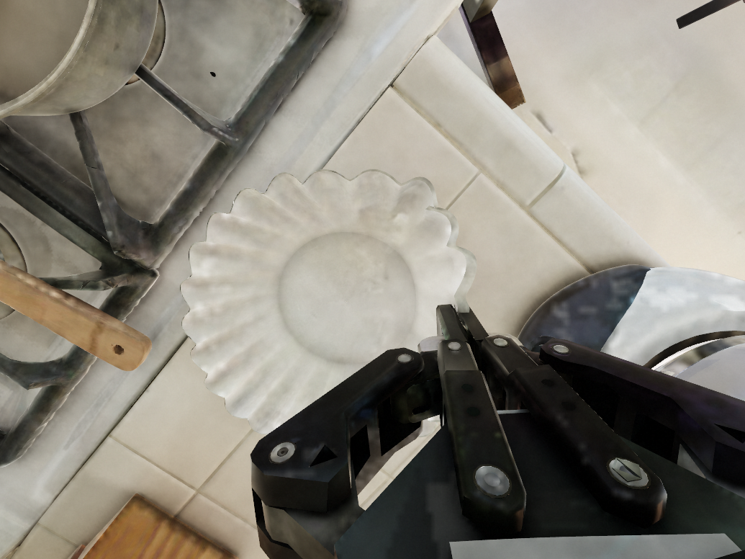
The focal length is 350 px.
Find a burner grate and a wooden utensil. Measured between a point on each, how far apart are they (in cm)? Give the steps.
Burner grate: at (99, 206), depth ≈ 21.8 cm
Wooden utensil: at (122, 350), depth ≈ 23.7 cm
Difference across the image ≈ 9.5 cm
Depth difference = 23.7 - 21.8 = 1.9 cm
Straight-line distance = sqrt(difference across the image^2 + depth difference^2) = sqrt(9.5^2 + 1.9^2) = 9.7 cm
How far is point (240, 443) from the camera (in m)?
0.278
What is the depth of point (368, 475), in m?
0.100
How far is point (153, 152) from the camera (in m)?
0.266
